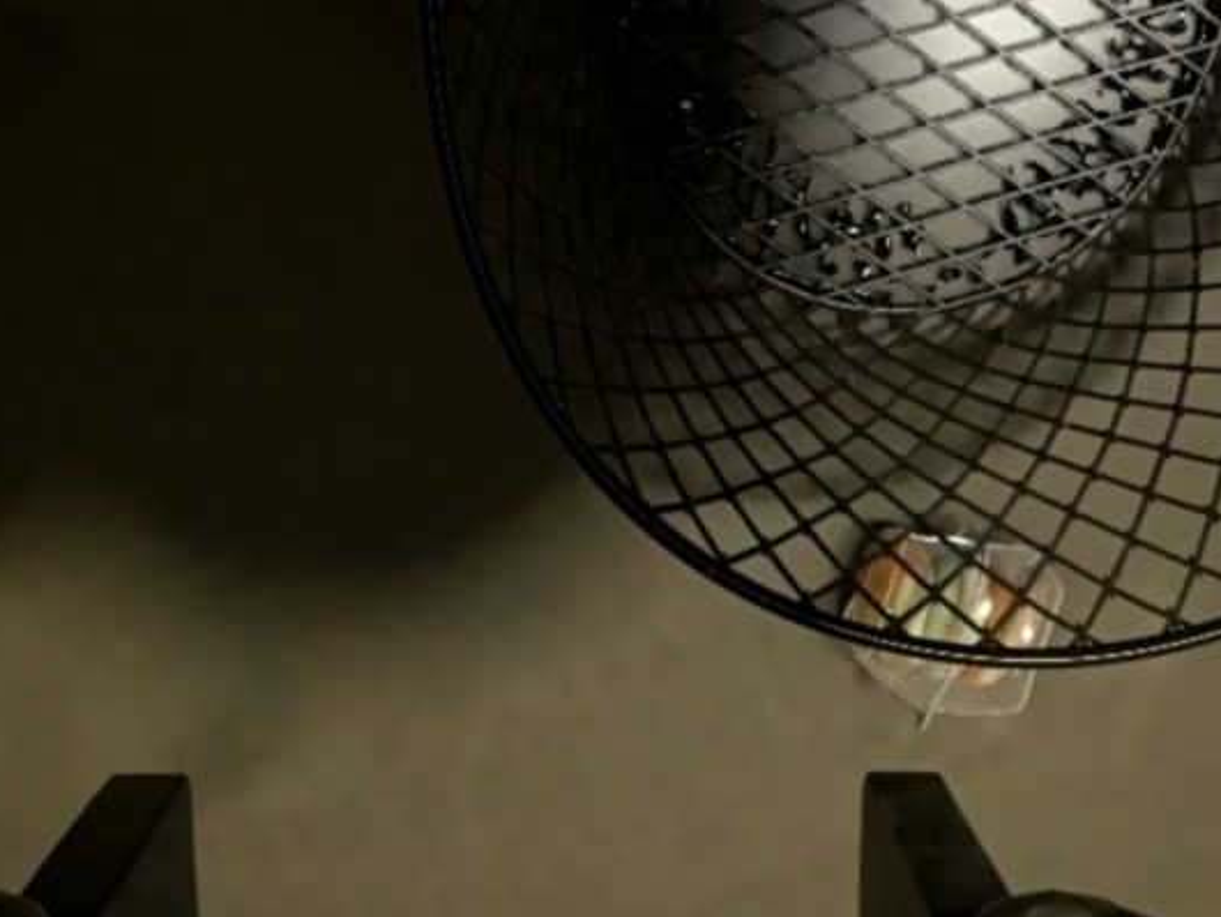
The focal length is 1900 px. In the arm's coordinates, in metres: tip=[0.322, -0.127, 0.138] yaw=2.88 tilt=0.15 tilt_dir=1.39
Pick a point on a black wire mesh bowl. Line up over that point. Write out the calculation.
Black wire mesh bowl: pixel (1067, 657)
Where the gripper would land: (539, 370)
Offset right in the picture: about 0.077 m
Offset up in the picture: about -0.017 m
Picture right, in the arm's axes = (cos(yaw), sin(yaw)) = (cos(2.88), sin(2.88)) = (-0.966, 0.259)
Picture up, in the arm's axes = (-sin(yaw), cos(yaw)) = (-0.259, -0.966)
Move = offset right * picture right + offset up * picture up = 0.077 * (-0.966, 0.259) + (-0.017) * (-0.259, -0.966) = (-0.070, 0.036) m
New position = tip + move = (0.322, -0.127) + (-0.070, 0.036) = (0.252, -0.091) m
Length of the move = sqrt((-0.070)^2 + 0.036^2) = 0.079 m
Lined up to begin with (within 0.02 m)? 0.079 >= 0.02, so no
